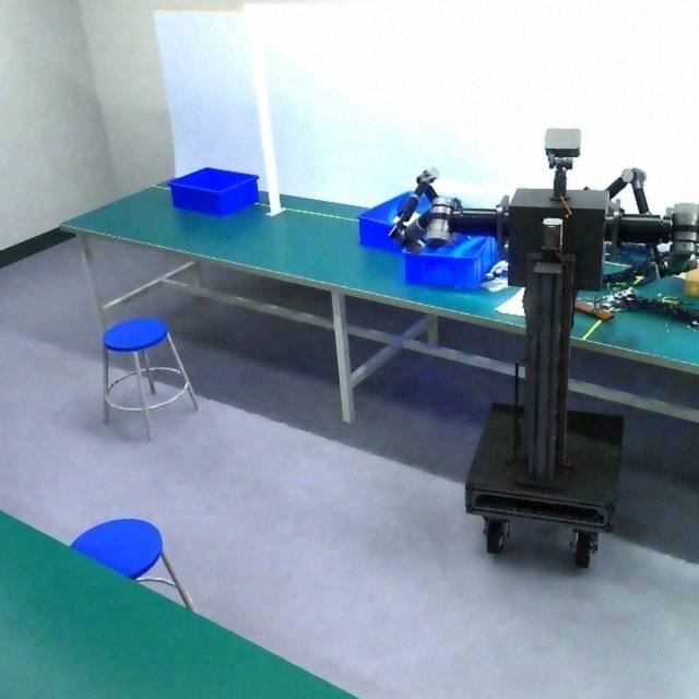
<question>Depth to point 249,429, please. In metres, please.</question>
<answer>4.15</answer>
<question>Point 353,422 — depth? In metres, please.</question>
<answer>4.14</answer>
<question>am i right that point 340,506 is further from camera than point 520,217</question>
<answer>Yes</answer>
<question>Is point 692,403 nearer than 2 m to the camera or not?</question>
<answer>No</answer>
<question>Tell me which of point 291,419 and point 154,548 sits nearer to the lens.</question>
<answer>point 154,548</answer>
<question>Give the 3D distance separating point 249,429 and point 353,422. In metres, please.</question>
<answer>0.49</answer>
